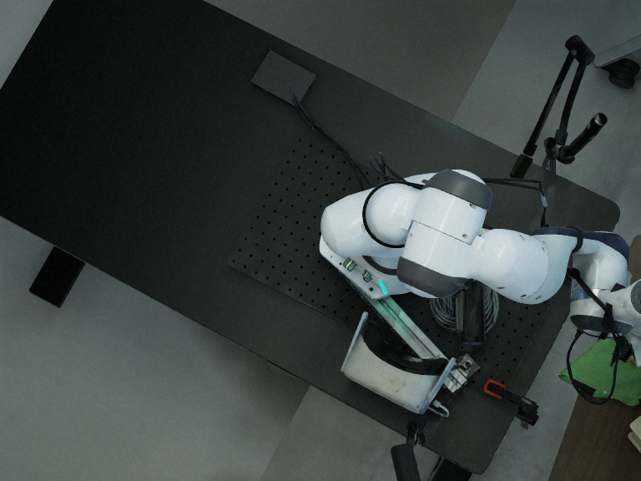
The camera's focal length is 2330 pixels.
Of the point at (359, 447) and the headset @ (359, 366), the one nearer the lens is the headset @ (359, 366).
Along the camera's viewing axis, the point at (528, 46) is 5.42 meters out.
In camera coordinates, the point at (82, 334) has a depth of 5.33 meters.
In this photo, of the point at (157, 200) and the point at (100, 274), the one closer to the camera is the point at (157, 200).
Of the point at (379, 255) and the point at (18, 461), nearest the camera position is the point at (379, 255).
